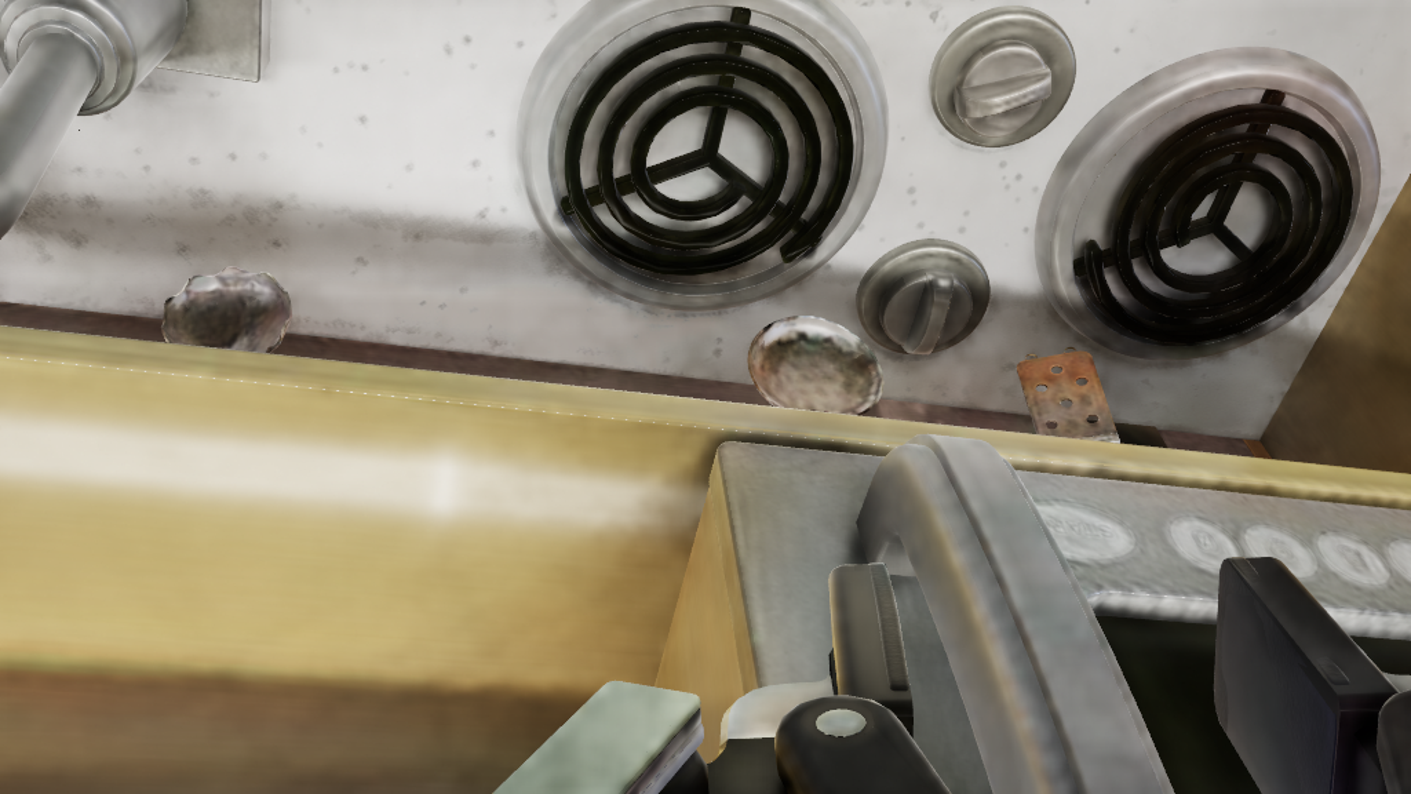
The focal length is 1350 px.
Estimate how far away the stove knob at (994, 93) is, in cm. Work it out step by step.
Real size ~ 3.5 cm
Edge pixels: (964, 124), (1037, 51)
Apparent size = sqrt((1037 - 964)**2 + (124 - 51)**2) = 103 px
Distance from the camera = focal length * real size / apparent size = 1350 * 3.5 / 103 = 45.9 cm
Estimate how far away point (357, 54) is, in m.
0.460
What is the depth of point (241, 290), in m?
0.435
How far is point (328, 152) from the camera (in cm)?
48.0
